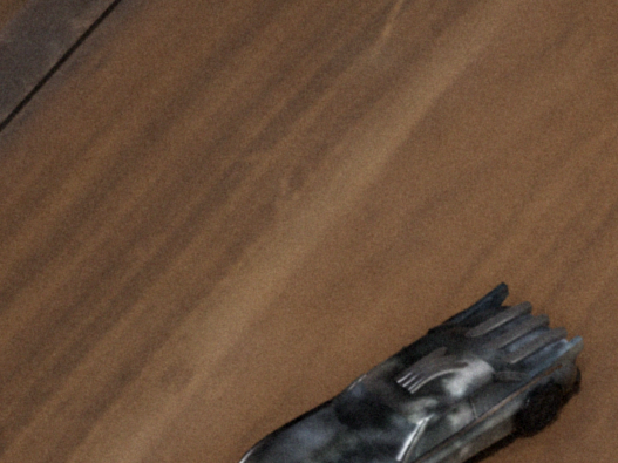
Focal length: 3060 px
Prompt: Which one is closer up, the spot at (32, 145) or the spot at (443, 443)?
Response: The spot at (443, 443)

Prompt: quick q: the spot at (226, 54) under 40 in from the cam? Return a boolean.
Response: True

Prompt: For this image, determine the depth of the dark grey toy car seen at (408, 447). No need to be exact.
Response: Around 22 in

